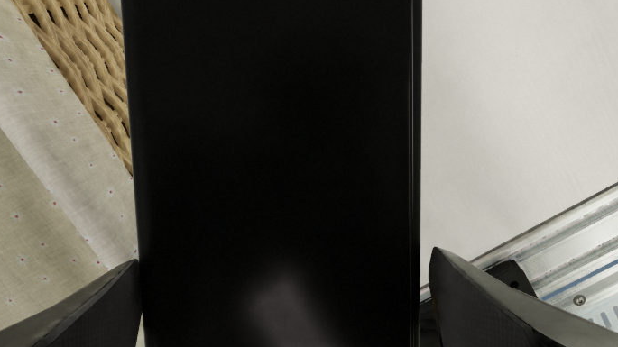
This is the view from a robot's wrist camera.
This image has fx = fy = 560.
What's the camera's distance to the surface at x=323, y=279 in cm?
It's roughly 14.3 centimeters from the lens.
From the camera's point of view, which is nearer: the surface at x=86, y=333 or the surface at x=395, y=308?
Closer: the surface at x=86, y=333
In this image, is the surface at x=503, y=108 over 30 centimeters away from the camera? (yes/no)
yes
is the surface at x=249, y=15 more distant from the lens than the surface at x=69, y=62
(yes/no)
no
